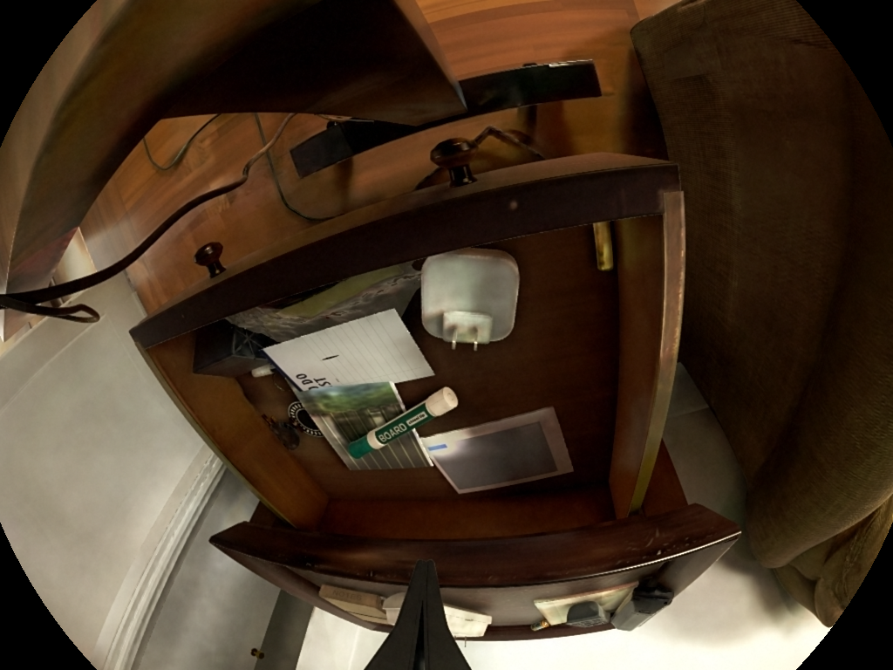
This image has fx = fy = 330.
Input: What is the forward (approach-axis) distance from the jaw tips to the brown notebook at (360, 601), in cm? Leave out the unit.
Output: 14.6
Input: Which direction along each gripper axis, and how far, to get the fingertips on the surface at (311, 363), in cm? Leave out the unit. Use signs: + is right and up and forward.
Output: -9.9, 2.1, 16.1
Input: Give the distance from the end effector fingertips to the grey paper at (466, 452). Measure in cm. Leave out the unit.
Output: 20.6
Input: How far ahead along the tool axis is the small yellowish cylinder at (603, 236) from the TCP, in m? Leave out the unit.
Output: 0.109
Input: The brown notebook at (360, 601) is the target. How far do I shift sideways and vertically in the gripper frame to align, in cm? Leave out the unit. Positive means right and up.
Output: -9.9, -29.3
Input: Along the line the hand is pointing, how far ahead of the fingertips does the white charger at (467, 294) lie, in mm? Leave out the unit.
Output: 123
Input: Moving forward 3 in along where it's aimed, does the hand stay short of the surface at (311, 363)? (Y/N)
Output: Y
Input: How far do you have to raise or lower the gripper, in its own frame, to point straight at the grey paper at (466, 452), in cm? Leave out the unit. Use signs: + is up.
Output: -7.7
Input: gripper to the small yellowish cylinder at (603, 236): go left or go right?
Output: right
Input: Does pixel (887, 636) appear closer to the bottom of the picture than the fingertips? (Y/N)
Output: Y
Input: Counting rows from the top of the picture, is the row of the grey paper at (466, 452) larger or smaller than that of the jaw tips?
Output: smaller
